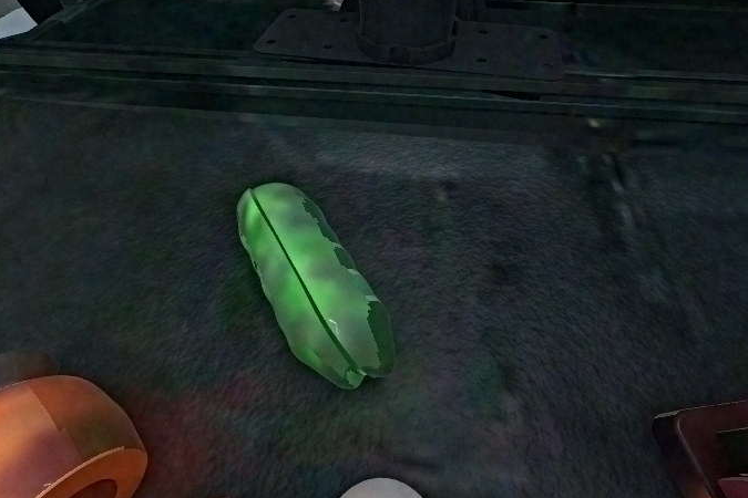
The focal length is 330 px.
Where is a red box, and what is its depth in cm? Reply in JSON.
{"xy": [744, 444], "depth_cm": 9.1}
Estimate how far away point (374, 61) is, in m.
0.207
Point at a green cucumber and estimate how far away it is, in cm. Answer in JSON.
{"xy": [354, 342], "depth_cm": 9.7}
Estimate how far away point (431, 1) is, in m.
0.180
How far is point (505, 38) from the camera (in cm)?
22.3
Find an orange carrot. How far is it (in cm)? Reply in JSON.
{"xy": [12, 480], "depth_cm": 7.2}
